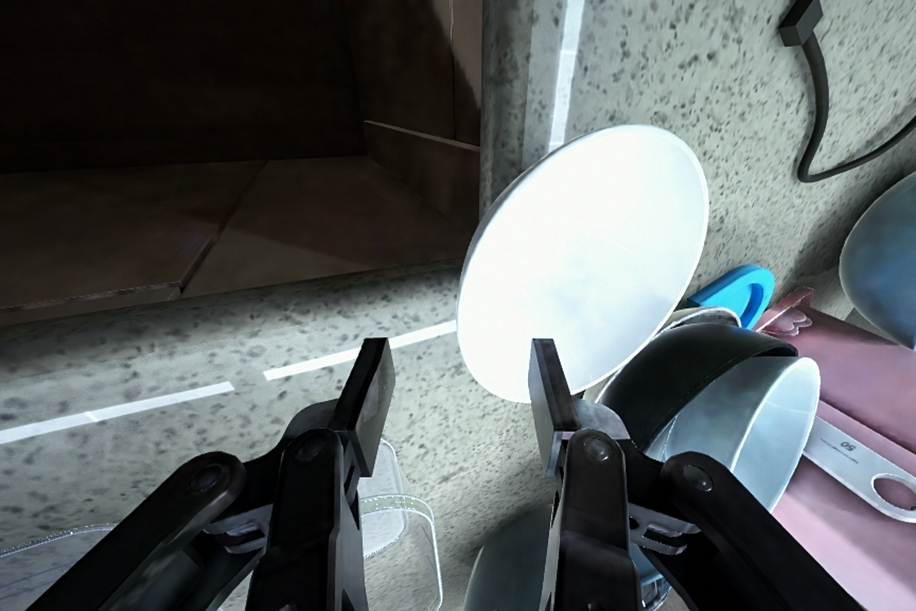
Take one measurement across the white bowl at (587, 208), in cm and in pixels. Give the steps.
Physical size ≈ 12.3 cm
Edge pixels: (470, 371), (692, 149)
Size in the image = √((692 − 470)² + (371 − 149)²) = 314 px
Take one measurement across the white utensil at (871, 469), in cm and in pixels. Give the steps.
Physical size ≈ 3.7 cm
Edge pixels: (857, 494), (880, 456)
Size in the image = √((880 − 857)² + (494 − 456)²) = 44 px
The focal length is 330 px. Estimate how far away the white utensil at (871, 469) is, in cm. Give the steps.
Depth = focal length × physical size ÷ size in the image = 330 × 3.7 ÷ 44 = 27.8 cm
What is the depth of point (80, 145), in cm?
67.8
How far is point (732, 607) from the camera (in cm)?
6.5
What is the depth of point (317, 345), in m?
0.169
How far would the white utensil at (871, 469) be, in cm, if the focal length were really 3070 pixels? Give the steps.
Depth = focal length × physical size ÷ size in the image = 3070 × 3.7 ÷ 44 = 258.2 cm
